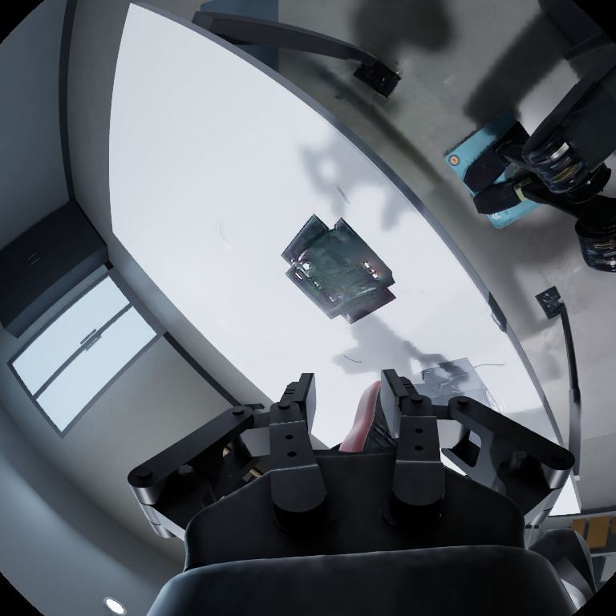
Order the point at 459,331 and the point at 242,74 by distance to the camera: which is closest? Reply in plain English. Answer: The point at 242,74 is closer.
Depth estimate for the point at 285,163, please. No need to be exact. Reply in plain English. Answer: Around 28 cm.
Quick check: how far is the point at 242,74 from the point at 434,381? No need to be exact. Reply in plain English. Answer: Close to 48 cm.
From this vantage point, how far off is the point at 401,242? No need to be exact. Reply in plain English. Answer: It's 28 cm away.
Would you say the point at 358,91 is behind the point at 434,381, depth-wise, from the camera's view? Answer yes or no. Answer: Yes
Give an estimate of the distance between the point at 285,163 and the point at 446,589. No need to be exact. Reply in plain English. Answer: Approximately 33 cm.
